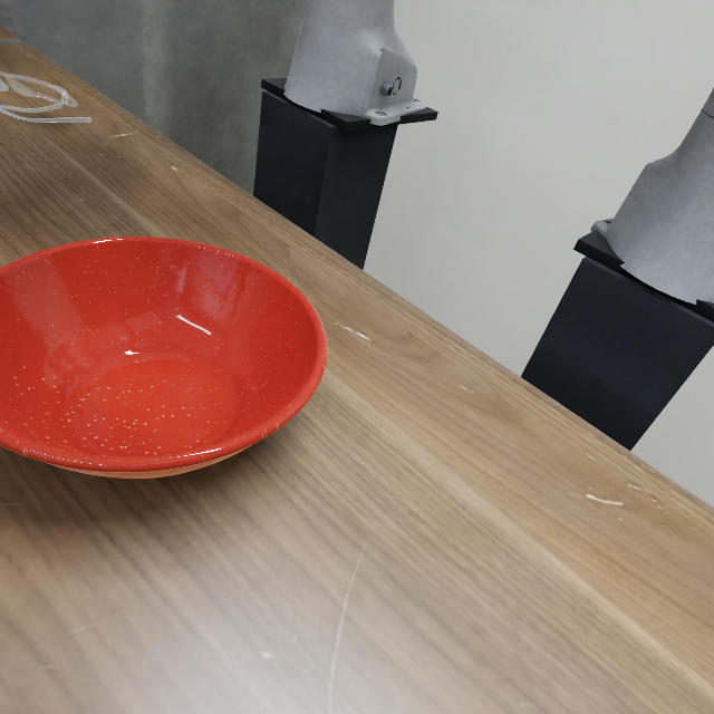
What's the camera's distance to the glasses at pixel x=37, y=89 in cm? Return JSON.
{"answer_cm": 52.0}
Report the point-to-point distance between the red bowl at pixel x=111, y=360 and the spot at x=129, y=279. Answer in cm. Return JSON.
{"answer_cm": 4.7}
Estimate the distance between the camera and the red bowl at pixel x=111, y=360. Answer in cm. Return JSON.
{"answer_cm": 29.7}
I'd like the distance from the camera to the spot at x=102, y=90. Answer in cm. Return JSON.
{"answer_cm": 102.6}
What is the direct line distance between the glasses at pixel x=37, y=89 and the spot at x=49, y=372 in cm? Return JSON.
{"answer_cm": 39.3}
Camera-to-spot at x=49, y=372 range in cm? Return JSON.
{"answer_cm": 27.0}
Hey, which is nearer the camera, the spot at x=8, y=128 or the spot at x=20, y=581? Return JSON.
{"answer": "spot at x=20, y=581"}
